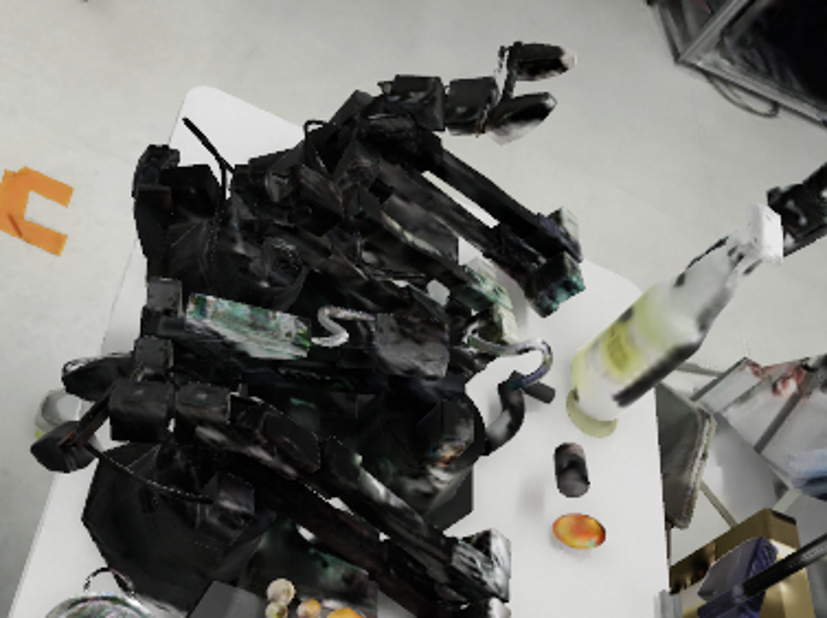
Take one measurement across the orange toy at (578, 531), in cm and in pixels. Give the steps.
True span ≈ 4.8 cm
Opposite edges: (552, 531), (604, 531)
Span in pixels = 604 − 552 = 52 px
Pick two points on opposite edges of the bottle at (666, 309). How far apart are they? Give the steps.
True span ≈ 7.4 cm
Opposite edges: (647, 290), (700, 345)
Span in pixels = √((700 − 647)² + (345 − 290)²) = 76 px
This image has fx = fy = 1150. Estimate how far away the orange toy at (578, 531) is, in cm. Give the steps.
Depth = focal length × true span ÷ span in pixels = 1150 × 4.8 ÷ 52 = 106.2 cm
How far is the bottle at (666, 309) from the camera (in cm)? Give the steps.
Depth = focal length × true span ÷ span in pixels = 1150 × 7.4 ÷ 76 = 112.0 cm
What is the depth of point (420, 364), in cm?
93.0
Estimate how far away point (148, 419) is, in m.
0.805
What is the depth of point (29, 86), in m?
2.062
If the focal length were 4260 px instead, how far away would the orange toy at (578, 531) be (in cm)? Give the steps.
Depth = focal length × true span ÷ span in pixels = 4260 × 4.8 ÷ 52 = 393.2 cm
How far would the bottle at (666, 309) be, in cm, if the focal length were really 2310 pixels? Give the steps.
Depth = focal length × true span ÷ span in pixels = 2310 × 7.4 ÷ 76 = 224.9 cm
